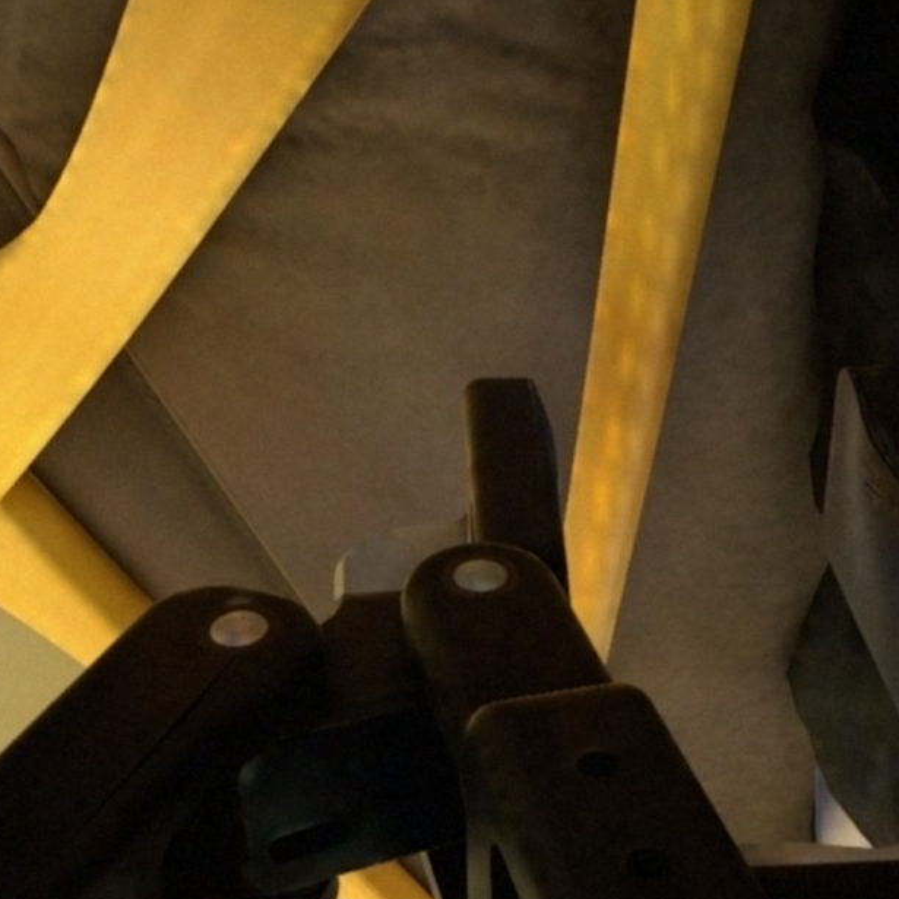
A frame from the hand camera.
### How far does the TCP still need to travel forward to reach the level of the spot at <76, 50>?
Roughly 3.5 centimetres.

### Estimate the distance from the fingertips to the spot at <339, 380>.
Roughly 6.2 centimetres.

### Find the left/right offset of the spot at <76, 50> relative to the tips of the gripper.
6.4 centimetres to the left.

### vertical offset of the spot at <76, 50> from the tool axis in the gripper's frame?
3.6 centimetres up.

